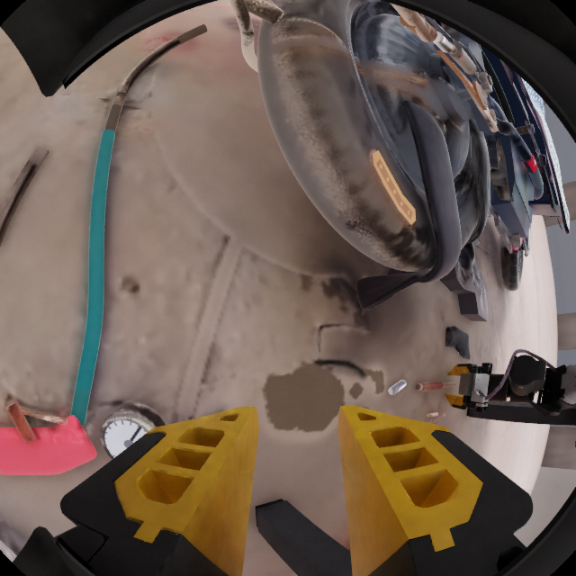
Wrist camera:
(1) whether the pink tyre inflator @ <58, 459> is farther from the viewer than the spot at <481, 493>
Solution: yep
(2) closer one? the spot at <220, 415> / the teal hose @ <76, 410>
Solution: spot at <220, 415>
(3) How far is the long metal bar @ <16, 194> from where the picture was taken in centimeters? Digits only.
Solution: 16
